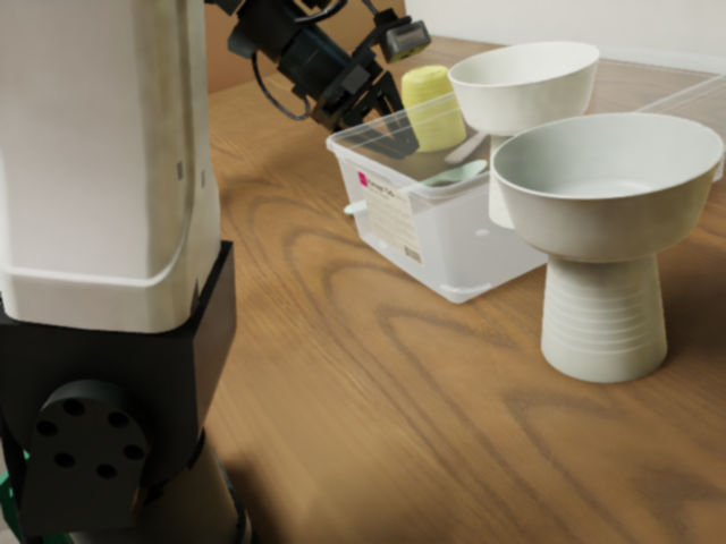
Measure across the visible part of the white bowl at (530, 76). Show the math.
Actual size ≈ 10.6 cm
Edge pixels: (459, 106), (596, 65)
Size in pixels = sqrt((596 - 459)^2 + (106 - 65)^2) = 143 px
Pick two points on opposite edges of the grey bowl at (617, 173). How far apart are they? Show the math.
Actual size ≈ 10.2 cm
Edge pixels: (500, 188), (709, 188)
Size in pixels = 709 - 500 = 209 px
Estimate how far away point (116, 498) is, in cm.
22.1
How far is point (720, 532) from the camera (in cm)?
30.5
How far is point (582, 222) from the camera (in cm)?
33.2
